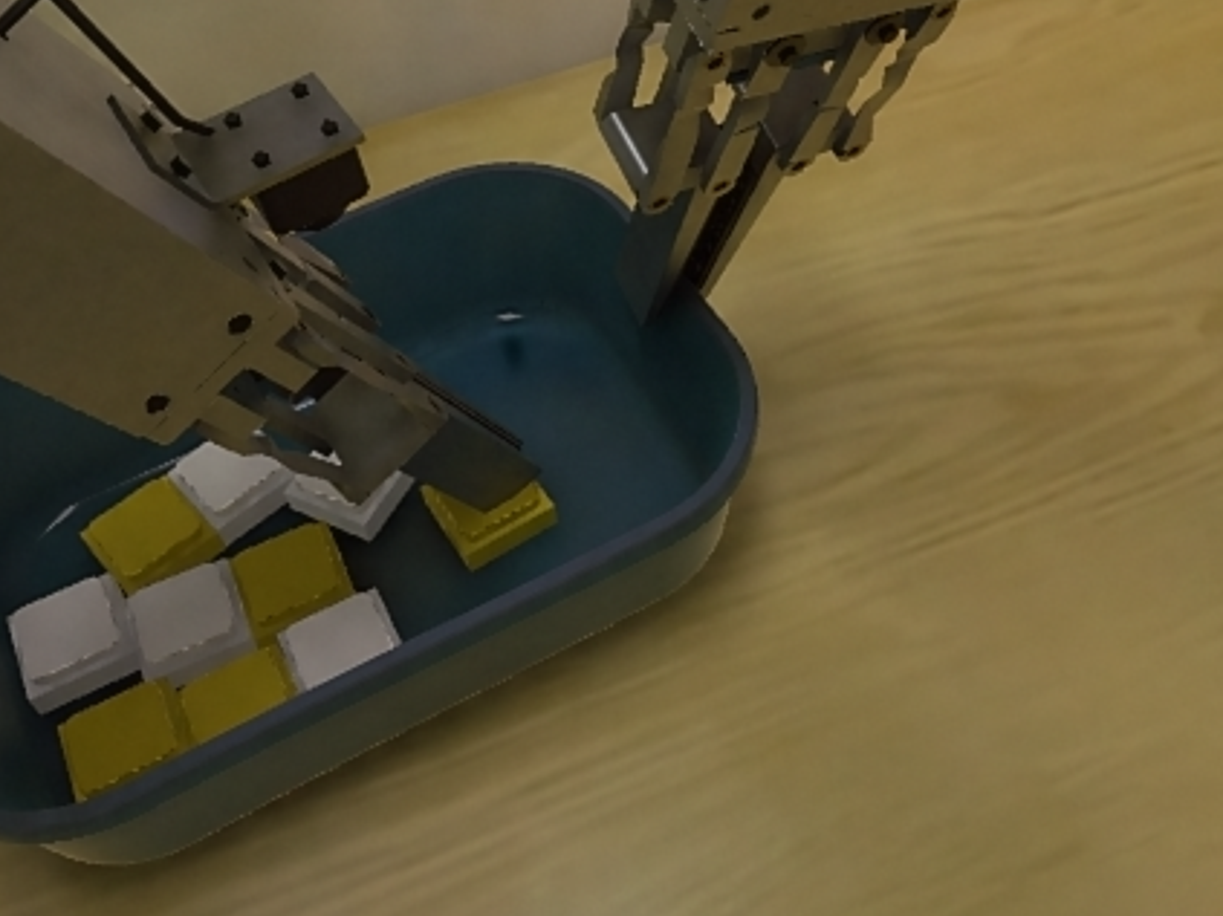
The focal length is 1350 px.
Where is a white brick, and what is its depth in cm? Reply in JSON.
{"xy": [50, 657], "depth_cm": 39.0}
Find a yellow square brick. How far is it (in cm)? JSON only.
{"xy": [516, 518], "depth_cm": 41.6}
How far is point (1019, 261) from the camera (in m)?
0.491
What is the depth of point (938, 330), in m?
0.472
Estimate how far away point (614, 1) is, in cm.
56.1
